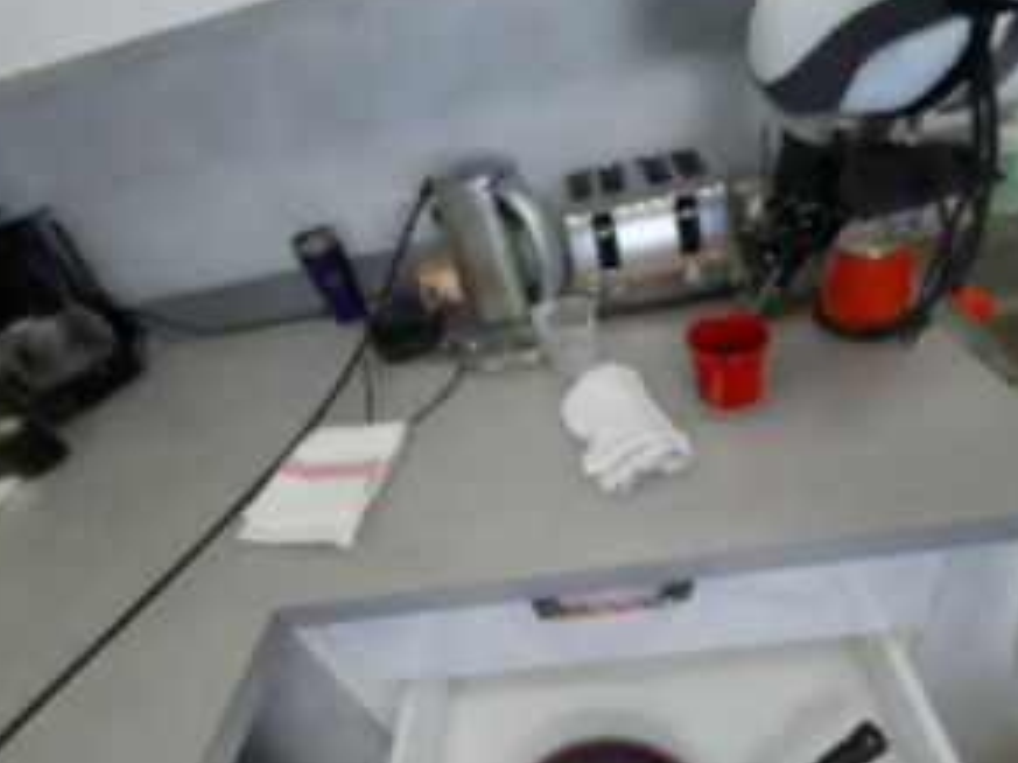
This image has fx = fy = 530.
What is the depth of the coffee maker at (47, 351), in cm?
92.8
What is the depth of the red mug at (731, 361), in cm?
63.5
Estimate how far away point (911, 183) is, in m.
0.391
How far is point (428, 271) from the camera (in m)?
0.977
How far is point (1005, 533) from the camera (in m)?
0.459
